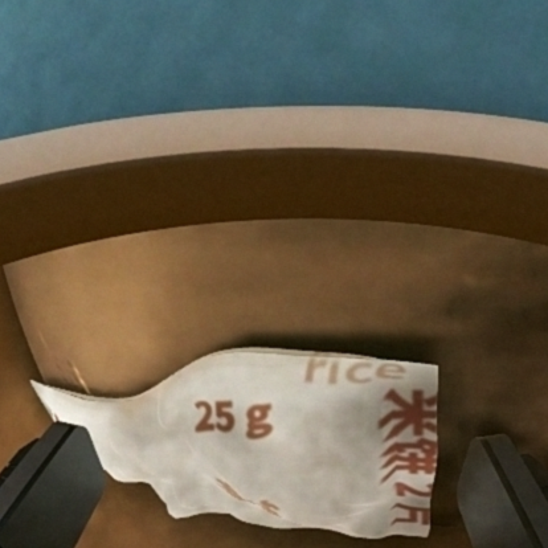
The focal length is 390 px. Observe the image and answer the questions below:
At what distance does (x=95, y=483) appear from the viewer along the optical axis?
80 millimetres

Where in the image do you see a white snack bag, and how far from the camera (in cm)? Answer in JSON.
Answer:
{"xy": [334, 459], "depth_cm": 7.1}

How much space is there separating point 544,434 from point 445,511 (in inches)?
1.74

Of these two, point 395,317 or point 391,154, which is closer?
point 391,154

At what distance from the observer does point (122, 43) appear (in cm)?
7.6

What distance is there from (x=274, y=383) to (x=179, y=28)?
76 mm

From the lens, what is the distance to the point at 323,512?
3.03 inches

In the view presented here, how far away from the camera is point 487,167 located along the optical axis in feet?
0.10

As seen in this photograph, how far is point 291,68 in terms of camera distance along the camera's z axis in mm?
67

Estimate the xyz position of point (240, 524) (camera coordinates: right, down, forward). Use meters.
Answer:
(-0.013, 0.086, 0.115)

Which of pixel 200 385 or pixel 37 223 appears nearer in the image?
pixel 37 223

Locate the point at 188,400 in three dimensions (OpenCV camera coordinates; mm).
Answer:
(-20, 29, 85)

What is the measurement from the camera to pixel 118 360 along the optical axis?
0.12m

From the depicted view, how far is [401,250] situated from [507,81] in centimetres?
3.7

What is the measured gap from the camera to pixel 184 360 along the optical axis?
104 millimetres

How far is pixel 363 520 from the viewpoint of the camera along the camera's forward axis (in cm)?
8.2

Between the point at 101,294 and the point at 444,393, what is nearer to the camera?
the point at 444,393
